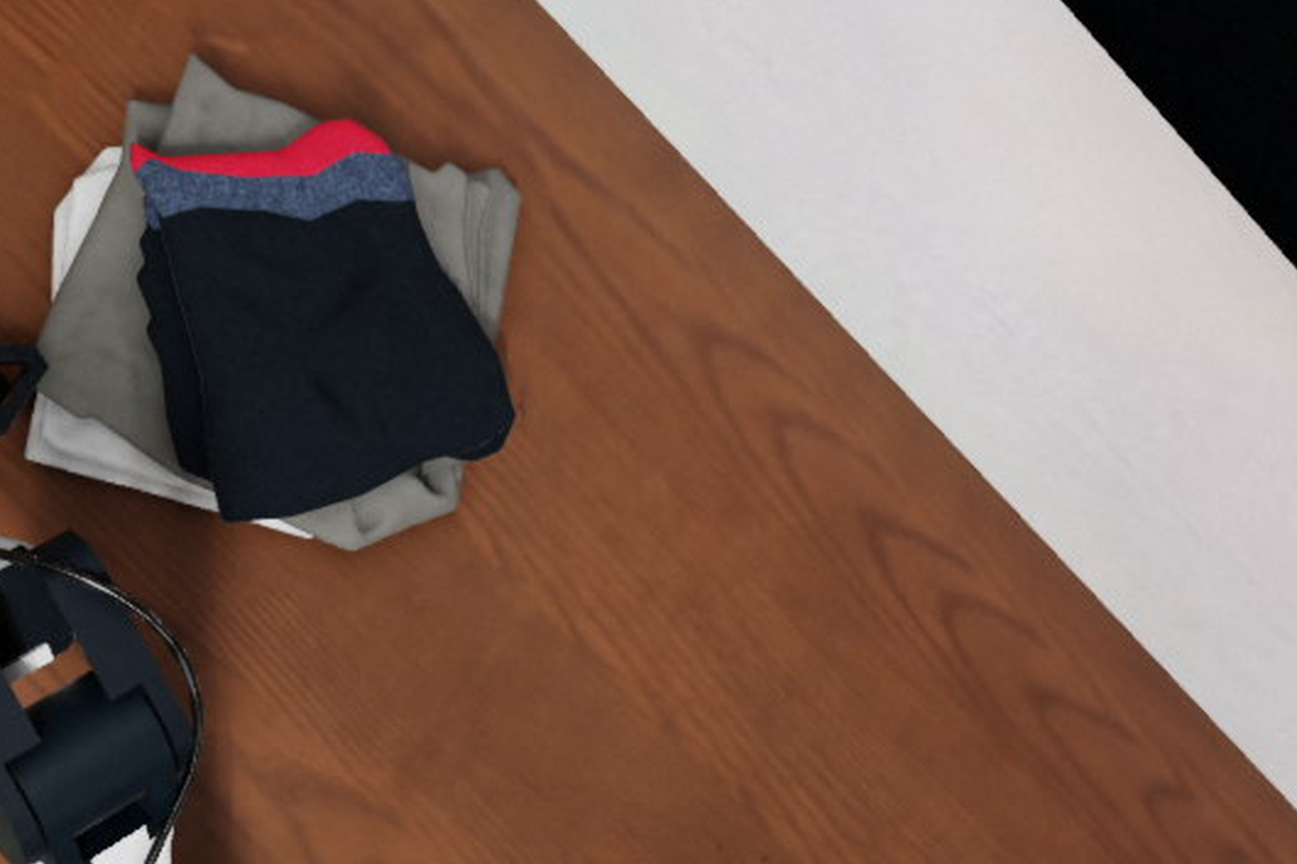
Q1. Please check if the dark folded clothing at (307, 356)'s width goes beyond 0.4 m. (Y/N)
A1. N

